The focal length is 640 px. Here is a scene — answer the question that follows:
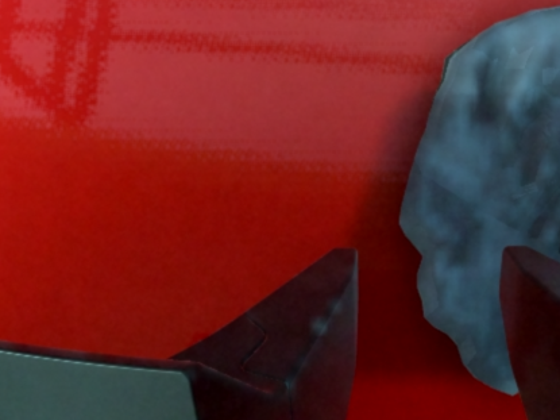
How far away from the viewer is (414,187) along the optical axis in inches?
5.91

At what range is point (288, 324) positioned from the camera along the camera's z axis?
0.075 meters

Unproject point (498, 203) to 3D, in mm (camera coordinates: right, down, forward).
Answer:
(51, -1, 144)

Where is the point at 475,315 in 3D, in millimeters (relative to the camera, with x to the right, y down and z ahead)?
(44, 25, 141)

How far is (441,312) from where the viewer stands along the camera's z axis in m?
0.143

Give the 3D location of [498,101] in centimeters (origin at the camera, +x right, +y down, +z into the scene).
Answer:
(5.4, -2.6, 14.8)

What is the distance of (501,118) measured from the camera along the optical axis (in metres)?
0.147

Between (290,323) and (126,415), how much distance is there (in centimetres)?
3.7

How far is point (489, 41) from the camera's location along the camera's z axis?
15.3 centimetres

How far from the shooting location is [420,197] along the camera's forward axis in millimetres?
147

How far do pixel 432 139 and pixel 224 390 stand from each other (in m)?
0.120

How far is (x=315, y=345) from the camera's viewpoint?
0.234 ft

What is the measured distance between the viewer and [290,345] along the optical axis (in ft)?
0.227

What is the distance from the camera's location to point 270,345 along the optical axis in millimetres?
69
